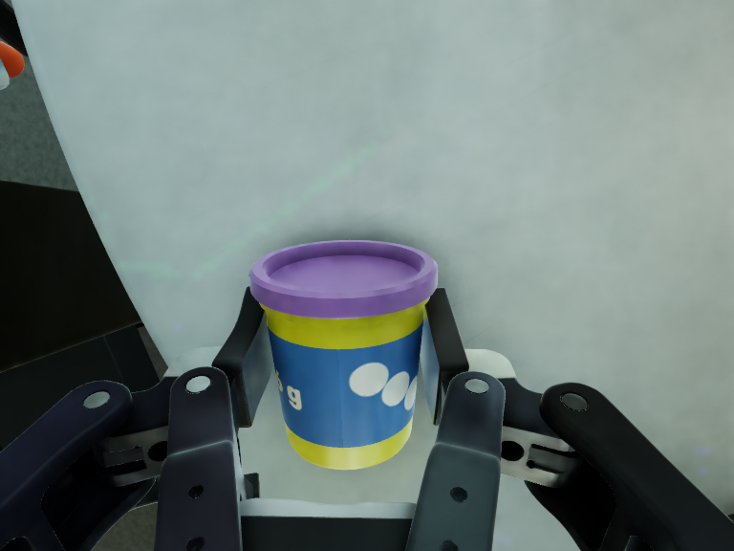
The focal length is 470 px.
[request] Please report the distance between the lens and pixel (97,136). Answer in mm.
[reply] approximately 167 millimetres
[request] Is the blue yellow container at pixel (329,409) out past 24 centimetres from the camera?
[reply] no
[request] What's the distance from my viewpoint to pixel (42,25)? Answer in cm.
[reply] approximately 16.4 centimetres
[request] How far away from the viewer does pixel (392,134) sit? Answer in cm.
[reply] approximately 15.7 centimetres
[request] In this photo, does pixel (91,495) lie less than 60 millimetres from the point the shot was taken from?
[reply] no
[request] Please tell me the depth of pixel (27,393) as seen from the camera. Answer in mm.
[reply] approximately 754 millimetres
